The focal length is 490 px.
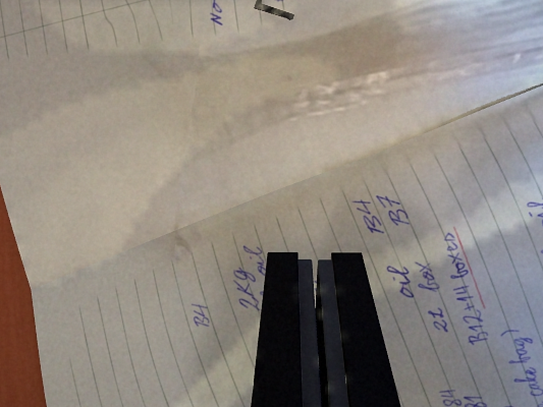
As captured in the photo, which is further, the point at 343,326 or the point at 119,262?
the point at 119,262

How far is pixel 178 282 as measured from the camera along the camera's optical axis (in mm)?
151

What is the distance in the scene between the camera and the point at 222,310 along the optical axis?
0.144 meters

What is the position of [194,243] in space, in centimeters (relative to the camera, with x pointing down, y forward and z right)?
(1.3, 15.3, -2.4)

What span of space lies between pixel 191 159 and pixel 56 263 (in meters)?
0.058

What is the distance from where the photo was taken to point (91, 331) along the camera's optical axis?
0.511 ft

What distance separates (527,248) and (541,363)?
3.2cm

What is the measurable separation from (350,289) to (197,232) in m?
0.070

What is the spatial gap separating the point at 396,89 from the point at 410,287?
0.189ft

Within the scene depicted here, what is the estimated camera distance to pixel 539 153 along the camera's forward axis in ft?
0.437

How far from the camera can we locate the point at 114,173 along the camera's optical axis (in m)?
0.156

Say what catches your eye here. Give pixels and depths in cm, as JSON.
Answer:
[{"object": "bent dark rod", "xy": [259, 6], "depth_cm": 14.4}]

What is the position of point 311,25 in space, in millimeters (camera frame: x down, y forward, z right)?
(-52, 143, 12)

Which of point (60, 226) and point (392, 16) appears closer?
point (392, 16)

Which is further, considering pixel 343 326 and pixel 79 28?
pixel 79 28

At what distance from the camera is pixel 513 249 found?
0.432 ft

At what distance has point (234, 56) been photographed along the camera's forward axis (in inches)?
5.76

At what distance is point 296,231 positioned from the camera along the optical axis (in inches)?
5.68
